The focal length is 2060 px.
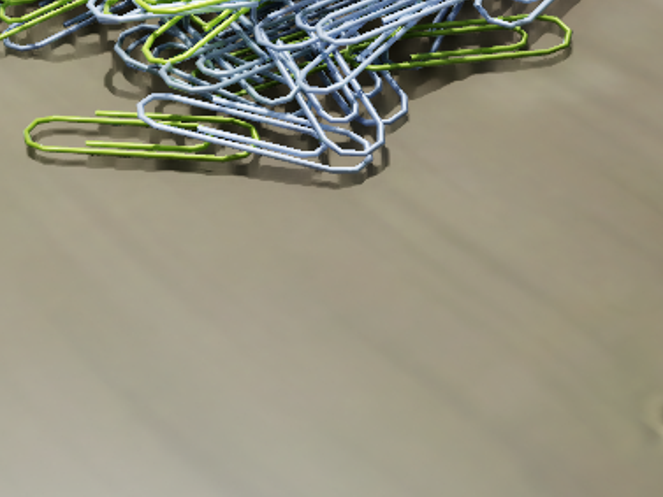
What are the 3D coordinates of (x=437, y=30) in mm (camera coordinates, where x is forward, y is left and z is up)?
(286, -15, 30)

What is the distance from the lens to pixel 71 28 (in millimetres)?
291

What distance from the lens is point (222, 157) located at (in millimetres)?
268

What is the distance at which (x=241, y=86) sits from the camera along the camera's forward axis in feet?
0.901

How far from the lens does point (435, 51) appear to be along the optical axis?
285 millimetres

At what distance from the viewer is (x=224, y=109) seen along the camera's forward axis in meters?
0.272

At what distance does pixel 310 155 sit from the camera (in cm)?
26.7

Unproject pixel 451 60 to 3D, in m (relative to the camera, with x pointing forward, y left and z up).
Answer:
(0.282, -0.016, 0.026)

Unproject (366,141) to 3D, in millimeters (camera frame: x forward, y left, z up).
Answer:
(270, -5, 14)

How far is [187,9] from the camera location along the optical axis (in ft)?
0.902

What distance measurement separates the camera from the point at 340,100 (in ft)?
0.909

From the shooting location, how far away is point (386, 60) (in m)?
0.283
